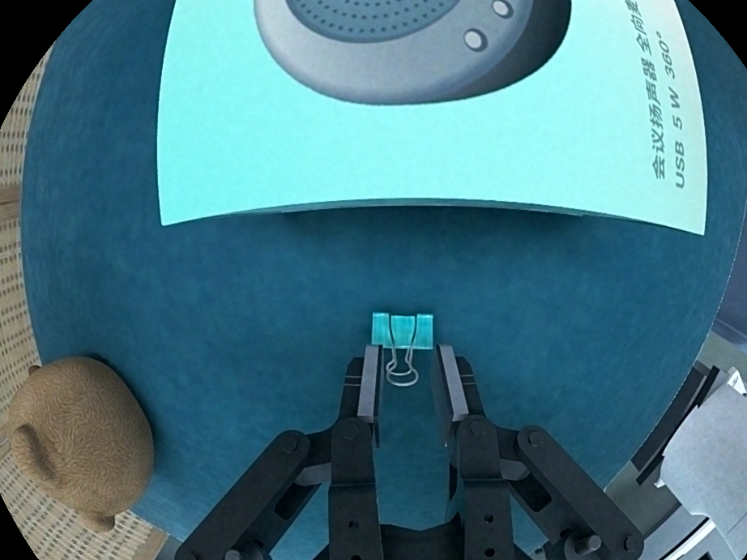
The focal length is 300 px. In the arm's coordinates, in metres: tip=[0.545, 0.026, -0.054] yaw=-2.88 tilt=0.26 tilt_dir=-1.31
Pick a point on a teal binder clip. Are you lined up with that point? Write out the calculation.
Teal binder clip: at (404, 335)
Where the gripper would land: (405, 337)
Error right in the image ≈ 0.000 m
Error up in the image ≈ 0.001 m
Image right, in the arm's axes = (cos(yaw), sin(yaw)) = (cos(-2.88), sin(-2.88)) = (-0.966, -0.259)
Image up, in the arm's axes = (-sin(yaw), cos(yaw)) = (0.259, -0.966)
Move = error right × image right + error up × image up = 0.000 × (-0.966, -0.259) + 0.001 × (0.259, -0.966) = (0.000, -0.001) m
Target = tip + move = (0.545, 0.026) + (0.000, -0.001) = (0.545, 0.025) m
Length of the move = √(0.000² + (-0.001)²) = 0.001 m
Lined up (within 0.02 m)? 0.001 < 0.02, so yes
